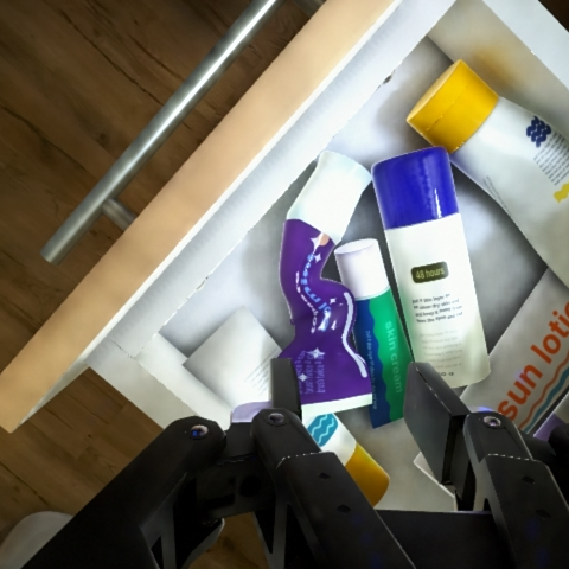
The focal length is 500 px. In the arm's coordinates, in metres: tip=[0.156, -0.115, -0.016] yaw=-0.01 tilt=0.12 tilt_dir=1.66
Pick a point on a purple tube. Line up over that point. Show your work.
Purple tube: pixel (313, 319)
Spot straight below the gripper: (320, 333)
Error right in the image ≈ -0.004 m
Error up in the image ≈ 0.007 m
Image right, in the arm's axes = (cos(yaw), sin(yaw)) = (cos(-0.01), sin(-0.01)) = (1.000, -0.010)
Image up, in the arm's axes = (-sin(yaw), cos(yaw)) = (0.010, 1.000)
Move = error right * image right + error up * image up = -0.004 * (1.000, -0.010) + 0.007 * (0.010, 1.000) = (-0.004, 0.007) m
New position = tip + move = (0.156, -0.115) + (-0.004, 0.007) = (0.152, -0.108) m
Distance to move = sqrt((-0.004)^2 + 0.007^2) = 0.008 m
Lined up already (within 0.02 m)? 0.008 < 0.02, so yes
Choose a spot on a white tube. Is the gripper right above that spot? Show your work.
White tube: pixel (524, 154)
Spot straight below the gripper: (320, 333)
Error right in the image ≈ 0.093 m
Error up in the image ≈ 0.090 m
Image right, in the arm's axes = (cos(yaw), sin(yaw)) = (cos(-0.01), sin(-0.01)) = (1.000, -0.010)
Image up, in the arm's axes = (-sin(yaw), cos(yaw)) = (0.010, 1.000)
Move = error right * image right + error up * image up = 0.093 * (1.000, -0.010) + 0.090 * (0.010, 1.000) = (0.094, 0.089) m
New position = tip + move = (0.156, -0.115) + (0.094, 0.089) = (0.250, -0.026) m
Distance to move = sqrt(0.094^2 + 0.089^2) = 0.129 m
Lined up (within 0.02 m)? 0.129 >= 0.02, so no
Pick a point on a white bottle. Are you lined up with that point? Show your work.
White bottle: pixel (451, 291)
Spot straight below the gripper: (320, 333)
Error right in the image ≈ 0.061 m
Error up in the image ≈ 0.025 m
Image right, in the arm's axes = (cos(yaw), sin(yaw)) = (cos(-0.01), sin(-0.01)) = (1.000, -0.010)
Image up, in the arm's axes = (-sin(yaw), cos(yaw)) = (0.010, 1.000)
Move = error right * image right + error up * image up = 0.061 * (1.000, -0.010) + 0.025 * (0.010, 1.000) = (0.061, 0.024) m
New position = tip + move = (0.156, -0.115) + (0.061, 0.024) = (0.217, -0.091) m
Distance to move = sqrt(0.061^2 + 0.024^2) = 0.066 m
Lined up (within 0.02 m)? 0.066 >= 0.02, so no
